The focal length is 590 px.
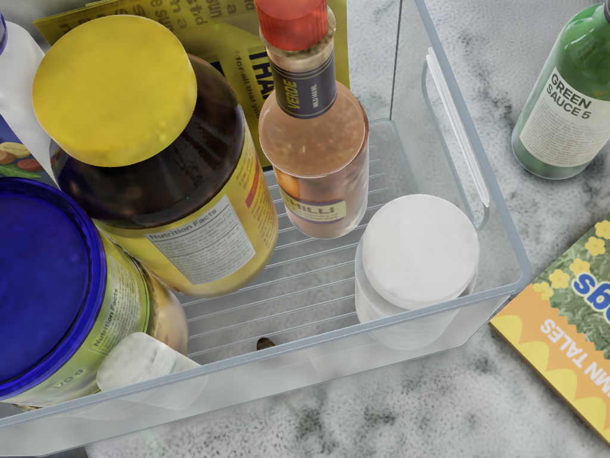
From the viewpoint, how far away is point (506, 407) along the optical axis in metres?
0.31

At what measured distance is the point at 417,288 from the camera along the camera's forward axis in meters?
0.23

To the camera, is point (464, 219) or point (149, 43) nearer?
point (149, 43)

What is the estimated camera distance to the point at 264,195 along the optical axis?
290 millimetres

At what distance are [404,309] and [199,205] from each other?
0.308ft

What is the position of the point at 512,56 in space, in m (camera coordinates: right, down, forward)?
(0.136, -0.112, 0.384)

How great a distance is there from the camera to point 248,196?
0.855 feet

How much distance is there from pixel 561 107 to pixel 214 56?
0.17 metres

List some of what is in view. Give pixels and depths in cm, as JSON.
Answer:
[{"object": "red-capped bottle", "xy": [335, 173], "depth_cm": 26.4}]

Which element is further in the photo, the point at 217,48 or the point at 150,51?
the point at 217,48

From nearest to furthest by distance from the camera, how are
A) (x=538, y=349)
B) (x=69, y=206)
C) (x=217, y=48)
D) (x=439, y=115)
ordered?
(x=69, y=206), (x=217, y=48), (x=538, y=349), (x=439, y=115)

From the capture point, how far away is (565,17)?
0.39m

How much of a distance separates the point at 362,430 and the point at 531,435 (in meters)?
0.09

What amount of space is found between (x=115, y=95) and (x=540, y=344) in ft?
0.80

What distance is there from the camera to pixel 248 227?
27.9 centimetres

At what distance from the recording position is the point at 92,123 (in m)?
0.20

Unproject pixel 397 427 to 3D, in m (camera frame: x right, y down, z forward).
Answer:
(0.049, 0.105, 0.310)

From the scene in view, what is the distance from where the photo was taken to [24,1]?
22.7 cm
